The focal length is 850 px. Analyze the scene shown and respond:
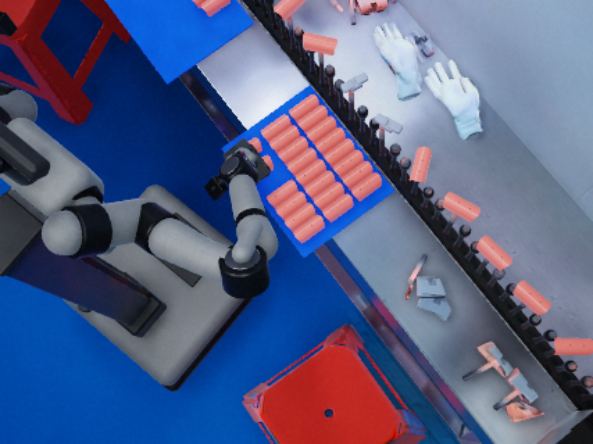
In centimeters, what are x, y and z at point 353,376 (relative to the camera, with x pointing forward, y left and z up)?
(220.2, -14.8, -40.2)

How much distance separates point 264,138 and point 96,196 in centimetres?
58.7

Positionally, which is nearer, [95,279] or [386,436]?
[95,279]

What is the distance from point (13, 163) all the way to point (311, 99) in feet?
2.749

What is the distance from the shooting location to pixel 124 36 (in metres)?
3.008

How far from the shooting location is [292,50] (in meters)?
2.106

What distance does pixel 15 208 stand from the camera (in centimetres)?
162.3

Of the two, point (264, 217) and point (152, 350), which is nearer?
point (264, 217)

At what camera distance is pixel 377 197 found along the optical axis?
200.3cm

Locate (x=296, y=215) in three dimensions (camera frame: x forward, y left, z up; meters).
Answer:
(1.974, 0.000, 0.015)

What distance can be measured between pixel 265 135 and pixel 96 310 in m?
0.636

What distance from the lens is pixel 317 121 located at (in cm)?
203.1

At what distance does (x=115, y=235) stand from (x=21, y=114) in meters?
0.338

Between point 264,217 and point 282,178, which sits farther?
point 282,178

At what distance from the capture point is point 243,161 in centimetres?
171.2

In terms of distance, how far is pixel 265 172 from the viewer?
1.886m

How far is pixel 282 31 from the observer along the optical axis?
2.074 metres
